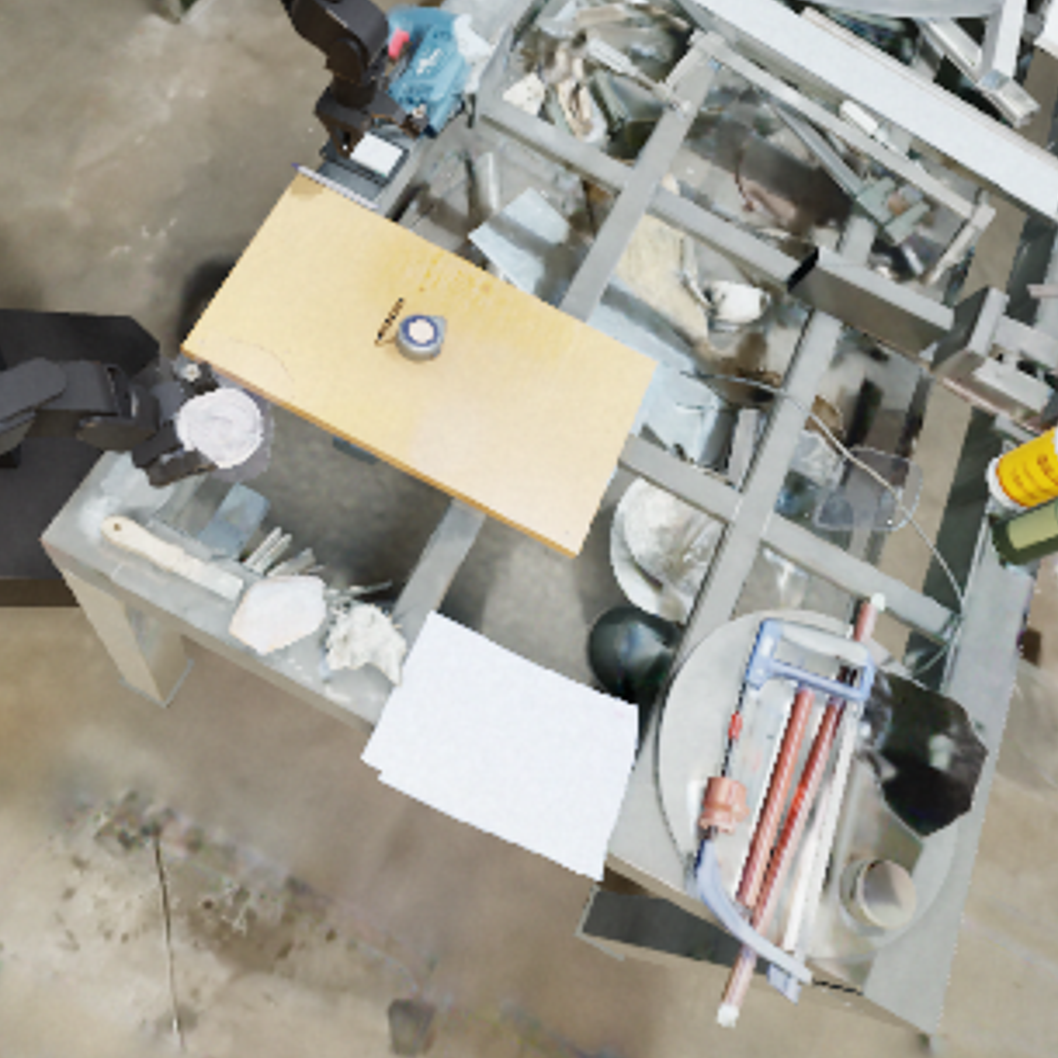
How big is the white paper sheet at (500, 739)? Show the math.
Real span ≈ 31.2 cm
Edges: (393, 690), (623, 797)
Span in the image = sqrt((623 - 393)^2 + (797 - 690)^2) = 254 px
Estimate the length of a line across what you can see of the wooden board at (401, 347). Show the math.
Real span ≈ 58.7 cm
Edges: (239, 263), (617, 461)
Span in the image = sqrt((617 - 239)^2 + (461 - 263)^2) = 427 px
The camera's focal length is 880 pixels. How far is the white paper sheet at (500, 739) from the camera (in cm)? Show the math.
Depth = focal length * real span / span in the image = 880 * 31.2 / 254 = 108.1 cm
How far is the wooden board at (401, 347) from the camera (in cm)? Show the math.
Depth = focal length * real span / span in the image = 880 * 58.7 / 427 = 121.0 cm
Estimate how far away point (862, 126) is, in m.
1.536
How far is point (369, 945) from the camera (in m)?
1.829
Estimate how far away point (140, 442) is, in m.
0.952
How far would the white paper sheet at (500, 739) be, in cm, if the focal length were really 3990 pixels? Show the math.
Depth = focal length * real span / span in the image = 3990 * 31.2 / 254 = 490.1 cm
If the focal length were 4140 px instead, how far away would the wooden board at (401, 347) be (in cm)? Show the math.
Depth = focal length * real span / span in the image = 4140 * 58.7 / 427 = 569.1 cm
